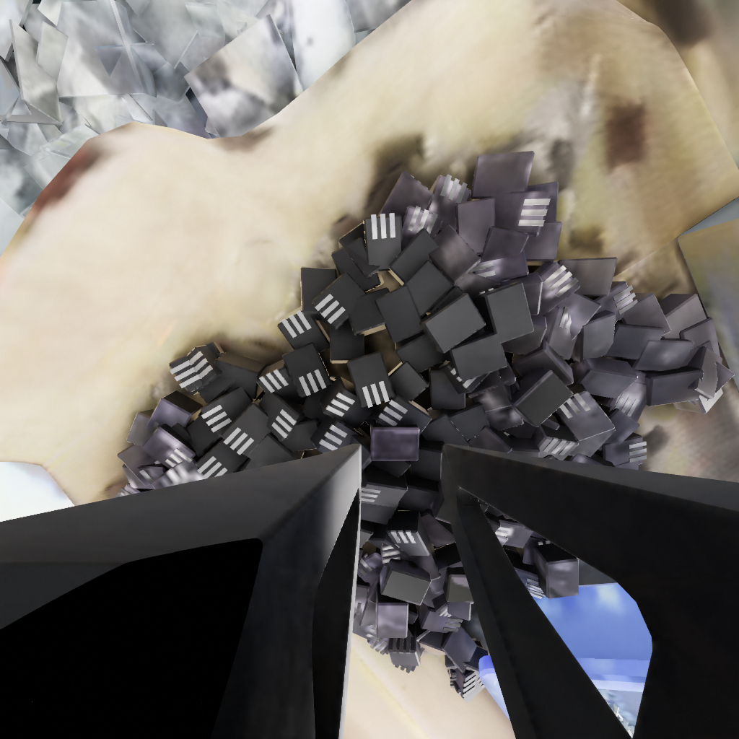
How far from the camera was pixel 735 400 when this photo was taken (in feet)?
0.39

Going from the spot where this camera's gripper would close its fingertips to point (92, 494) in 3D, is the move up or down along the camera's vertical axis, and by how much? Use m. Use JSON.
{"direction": "down", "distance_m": 0.026}

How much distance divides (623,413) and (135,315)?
0.19m

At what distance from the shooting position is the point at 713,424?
0.12 meters

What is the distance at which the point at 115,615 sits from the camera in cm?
2.4

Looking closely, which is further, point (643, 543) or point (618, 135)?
point (618, 135)

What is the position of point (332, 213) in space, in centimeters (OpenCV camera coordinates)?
(-1.4, -5.8, 10.1)

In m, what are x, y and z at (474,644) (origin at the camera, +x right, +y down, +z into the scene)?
(0.049, 0.129, 0.127)

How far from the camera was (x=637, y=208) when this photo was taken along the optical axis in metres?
0.10

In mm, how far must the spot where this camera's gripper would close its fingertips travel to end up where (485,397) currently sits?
40

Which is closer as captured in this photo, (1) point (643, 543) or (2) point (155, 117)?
(1) point (643, 543)

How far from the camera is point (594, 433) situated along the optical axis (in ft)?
0.33

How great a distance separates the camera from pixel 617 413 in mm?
106

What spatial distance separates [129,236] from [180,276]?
0.02 m

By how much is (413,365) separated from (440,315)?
0.02 metres

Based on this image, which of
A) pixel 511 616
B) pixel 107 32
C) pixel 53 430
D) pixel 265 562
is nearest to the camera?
pixel 265 562

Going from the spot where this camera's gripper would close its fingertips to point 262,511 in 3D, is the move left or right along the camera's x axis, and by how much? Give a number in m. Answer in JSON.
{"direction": "left", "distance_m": 0.017}

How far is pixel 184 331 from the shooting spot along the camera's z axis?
4.25 inches

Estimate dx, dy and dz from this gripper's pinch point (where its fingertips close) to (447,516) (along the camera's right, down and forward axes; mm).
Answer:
(19, 24, 14)

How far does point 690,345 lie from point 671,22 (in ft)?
0.38

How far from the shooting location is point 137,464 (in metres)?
0.11

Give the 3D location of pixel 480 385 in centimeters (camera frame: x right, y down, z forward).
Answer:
(4.0, 0.6, 9.8)

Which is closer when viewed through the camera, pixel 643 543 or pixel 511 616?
pixel 643 543

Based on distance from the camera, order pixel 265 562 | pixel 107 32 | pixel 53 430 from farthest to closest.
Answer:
1. pixel 53 430
2. pixel 107 32
3. pixel 265 562

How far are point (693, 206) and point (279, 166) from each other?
149 millimetres

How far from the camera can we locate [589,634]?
10.2 cm

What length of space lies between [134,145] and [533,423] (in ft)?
0.45
